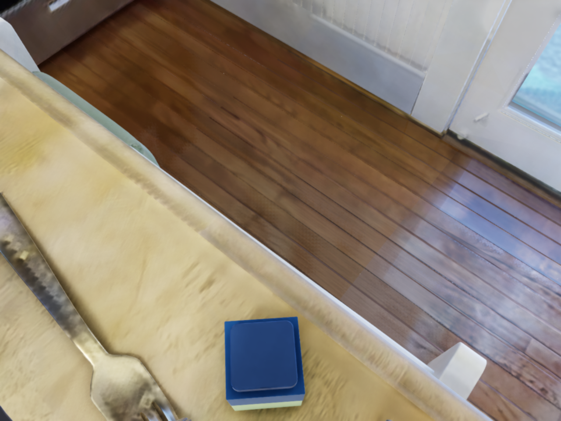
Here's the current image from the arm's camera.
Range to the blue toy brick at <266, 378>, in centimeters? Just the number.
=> 18.6
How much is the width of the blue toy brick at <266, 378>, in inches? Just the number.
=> 1.3
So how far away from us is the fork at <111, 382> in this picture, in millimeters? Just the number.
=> 223
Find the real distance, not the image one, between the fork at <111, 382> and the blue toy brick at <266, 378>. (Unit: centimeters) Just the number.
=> 8.6
